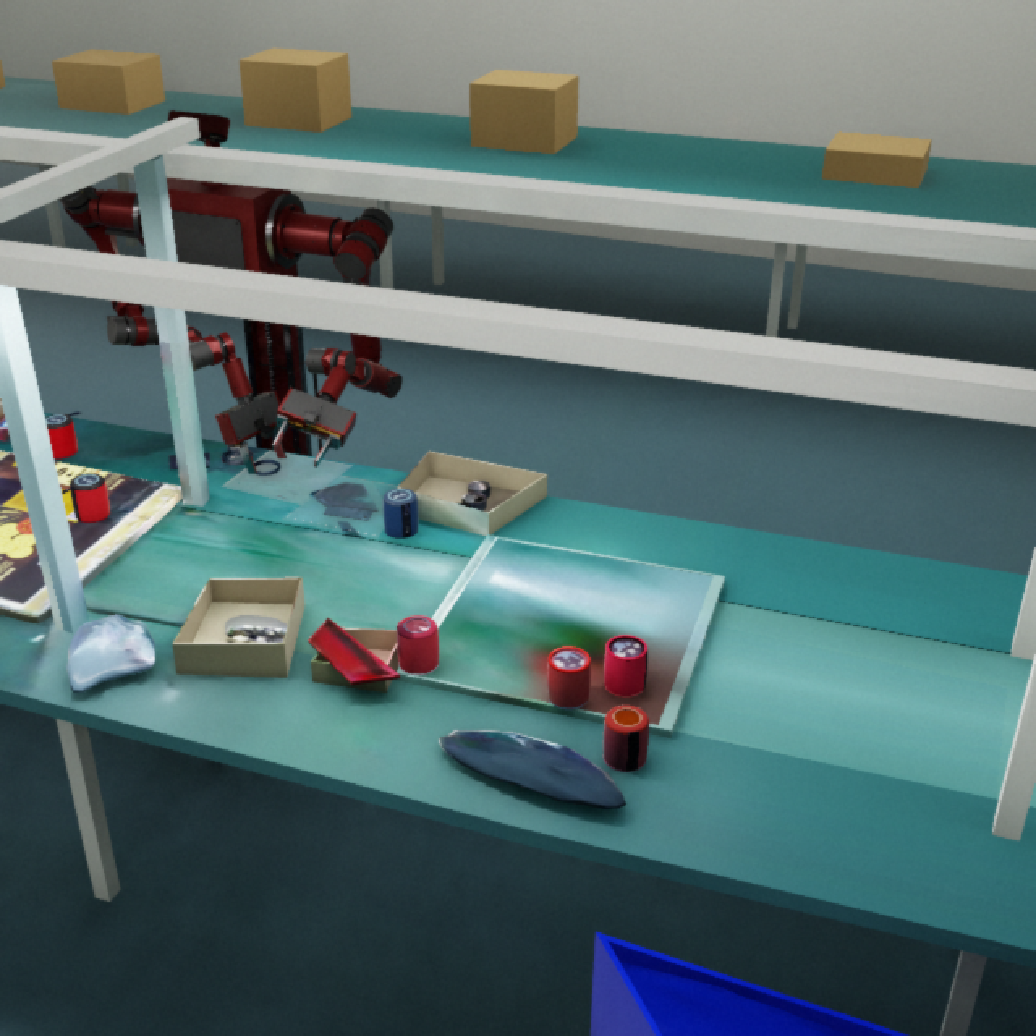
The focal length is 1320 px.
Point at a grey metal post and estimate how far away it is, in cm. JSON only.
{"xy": [196, 465], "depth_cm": 295.2}
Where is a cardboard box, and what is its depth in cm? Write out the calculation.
Position in the image: (441, 479)
Edges: (401, 482), (530, 507)
Size in the image = sqrt((530 - 401)**2 + (507 - 482)**2) = 131 px
Physical size ~ 29.8 cm
Distance = focal length * physical size / size in the image = 1320 * 29.8 / 131 = 300.3 cm
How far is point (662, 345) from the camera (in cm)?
181.9
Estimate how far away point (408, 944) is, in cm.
286.8
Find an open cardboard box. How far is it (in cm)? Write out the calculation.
Position in the image: (263, 645)
Edges: (184, 624), (299, 628)
Size in the image = sqrt((299 - 184)**2 + (628 - 624)**2) = 115 px
Physical size ~ 21.4 cm
Distance = focal length * physical size / size in the image = 1320 * 21.4 / 115 = 245.6 cm
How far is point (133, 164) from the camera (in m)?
2.557
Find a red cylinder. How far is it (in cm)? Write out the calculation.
Position in the image: (624, 683)
Edges: (625, 634), (625, 697)
Size in the image = 697 - 634 = 63 px
Physical size ~ 11.4 cm
Distance = focal length * physical size / size in the image = 1320 * 11.4 / 63 = 238.9 cm
